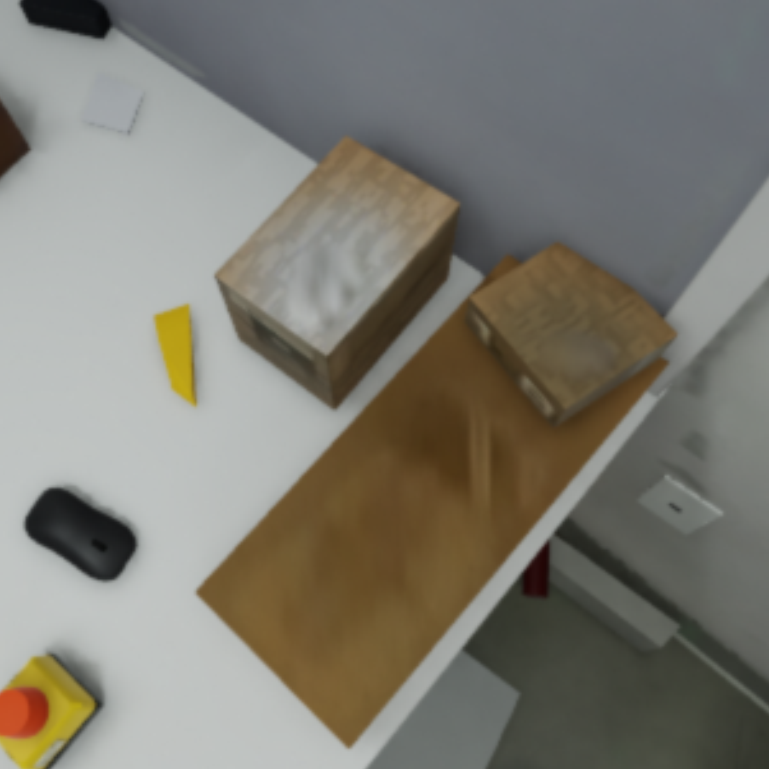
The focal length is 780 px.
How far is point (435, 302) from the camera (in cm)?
84.4
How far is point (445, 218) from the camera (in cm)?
72.0
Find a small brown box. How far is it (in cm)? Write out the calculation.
Pixel: (525, 312)
Endpoints: (518, 265), (617, 384)
Apparent span = sqrt((617 - 518)^2 + (384 - 265)^2) = 155 px
Physical span: about 13.5 cm
Distance = focal length * physical span / apparent span = 780 * 13.5 / 155 = 67.9 cm
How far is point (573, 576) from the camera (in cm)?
128.3
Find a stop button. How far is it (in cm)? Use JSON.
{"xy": [60, 698], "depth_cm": 67.8}
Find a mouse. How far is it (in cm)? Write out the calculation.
Pixel: (57, 507)
Endpoints: (34, 503), (127, 564)
Apparent span = sqrt((127 - 34)^2 + (564 - 503)^2) = 111 px
Physical span: about 11.3 cm
Distance = focal length * physical span / apparent span = 780 * 11.3 / 111 = 79.4 cm
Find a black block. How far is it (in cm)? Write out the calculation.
Pixel: (85, 16)
Endpoints: (20, 1), (109, 19)
Apparent span = sqrt((109 - 20)^2 + (19 - 1)^2) = 91 px
Physical span: about 12.5 cm
Distance = focal length * physical span / apparent span = 780 * 12.5 / 91 = 107.1 cm
